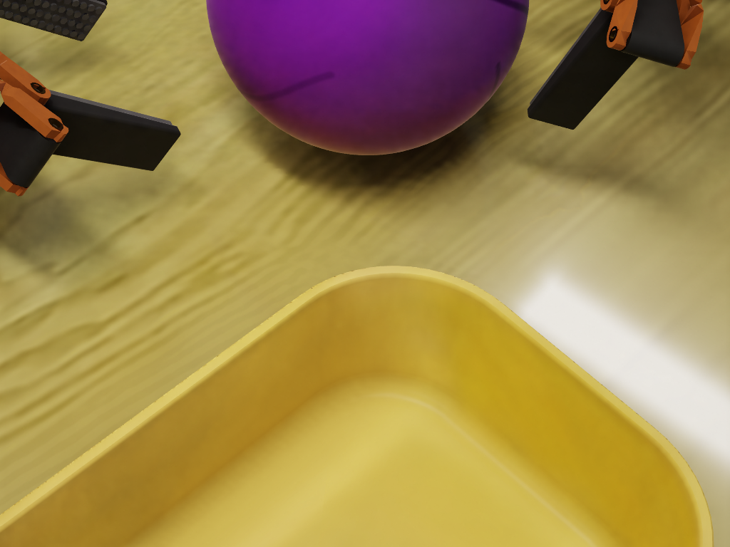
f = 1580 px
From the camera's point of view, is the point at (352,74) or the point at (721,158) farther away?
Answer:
the point at (721,158)
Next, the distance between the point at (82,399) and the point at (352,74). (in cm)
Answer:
15.7 centimeters
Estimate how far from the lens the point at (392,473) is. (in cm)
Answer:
57.7 centimeters
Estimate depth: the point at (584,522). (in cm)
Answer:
56.8 centimeters
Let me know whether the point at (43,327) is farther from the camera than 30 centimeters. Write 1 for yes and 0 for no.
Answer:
1
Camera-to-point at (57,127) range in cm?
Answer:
55.6 centimeters
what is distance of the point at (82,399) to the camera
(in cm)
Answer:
58.9 centimeters
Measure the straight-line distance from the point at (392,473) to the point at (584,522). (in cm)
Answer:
7.1 centimeters
